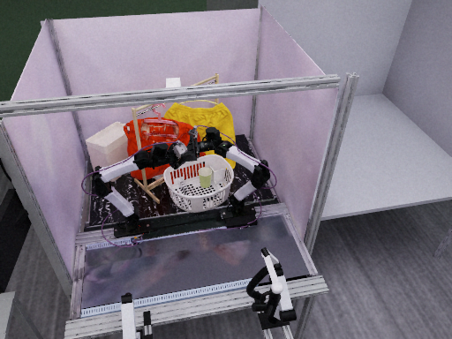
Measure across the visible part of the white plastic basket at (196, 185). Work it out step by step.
Real size ~ 40.4 cm
Edges: (169, 194), (233, 173)
Apparent size = sqrt((233 - 169)**2 + (194 - 173)**2) = 67 px
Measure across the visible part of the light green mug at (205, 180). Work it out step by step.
Real size ~ 13.2 cm
Edges: (205, 167), (205, 188)
Apparent size = 188 - 167 = 21 px
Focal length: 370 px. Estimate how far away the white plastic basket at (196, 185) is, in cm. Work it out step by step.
Depth = focal length * real size / apparent size = 370 * 40.4 / 67 = 223.1 cm
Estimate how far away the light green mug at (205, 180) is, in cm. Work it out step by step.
Depth = focal length * real size / apparent size = 370 * 13.2 / 21 = 232.6 cm
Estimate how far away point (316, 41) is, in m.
2.927
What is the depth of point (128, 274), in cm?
188.7
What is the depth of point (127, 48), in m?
2.227
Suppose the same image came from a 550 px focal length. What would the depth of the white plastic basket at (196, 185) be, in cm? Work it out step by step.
Depth = focal length * real size / apparent size = 550 * 40.4 / 67 = 331.6 cm
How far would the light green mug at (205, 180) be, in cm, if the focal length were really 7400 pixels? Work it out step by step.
Depth = focal length * real size / apparent size = 7400 * 13.2 / 21 = 4651.4 cm
